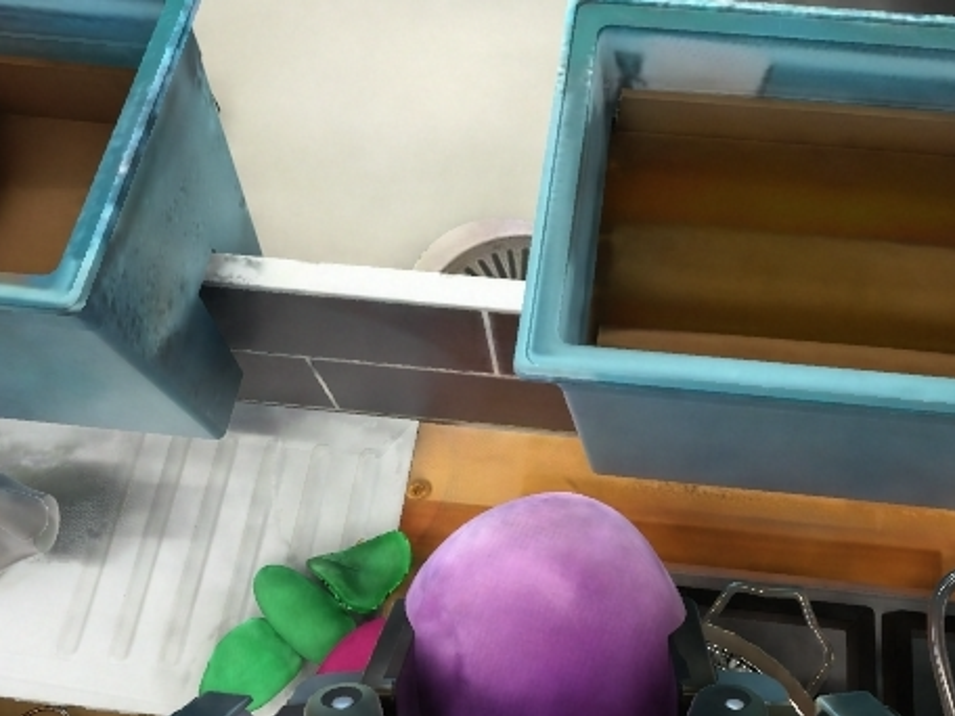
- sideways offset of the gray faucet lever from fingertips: 16.5 cm left
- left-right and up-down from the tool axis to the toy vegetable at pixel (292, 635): 8.7 cm left and 5.2 cm down
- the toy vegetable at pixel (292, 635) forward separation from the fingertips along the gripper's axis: 10.4 cm
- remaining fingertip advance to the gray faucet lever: 8.2 cm
